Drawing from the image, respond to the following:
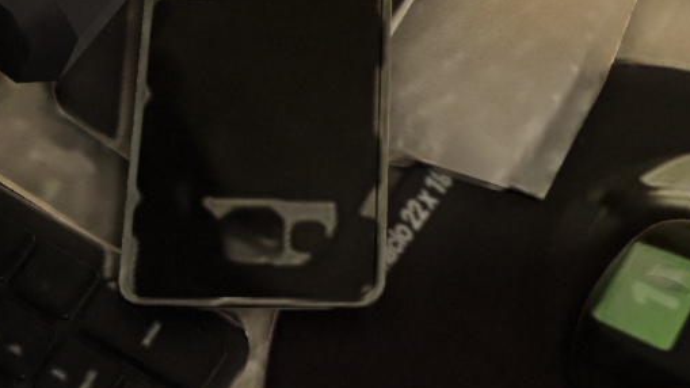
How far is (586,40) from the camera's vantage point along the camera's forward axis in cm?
53.4

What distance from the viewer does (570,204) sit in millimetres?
507

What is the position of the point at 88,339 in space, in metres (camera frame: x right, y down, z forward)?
(-0.064, 0.036, 0.466)

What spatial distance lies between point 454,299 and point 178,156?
82 mm

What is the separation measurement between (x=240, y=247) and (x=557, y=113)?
0.10 meters

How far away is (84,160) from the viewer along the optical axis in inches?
19.99

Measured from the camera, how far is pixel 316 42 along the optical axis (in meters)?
0.50

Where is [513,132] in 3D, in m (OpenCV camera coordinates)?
(0.047, -0.017, 0.515)

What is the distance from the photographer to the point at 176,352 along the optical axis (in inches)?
18.34

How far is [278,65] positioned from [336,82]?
1.7cm

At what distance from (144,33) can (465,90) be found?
0.09m

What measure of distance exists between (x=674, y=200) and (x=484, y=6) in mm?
81

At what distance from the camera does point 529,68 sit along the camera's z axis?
0.53 m

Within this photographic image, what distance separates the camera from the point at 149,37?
0.51 m

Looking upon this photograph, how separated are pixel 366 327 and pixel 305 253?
29 mm

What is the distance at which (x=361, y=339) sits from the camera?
48.4 centimetres

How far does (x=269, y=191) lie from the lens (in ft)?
1.58

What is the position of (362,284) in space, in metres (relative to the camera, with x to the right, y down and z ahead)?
(0.004, 0.023, 0.467)
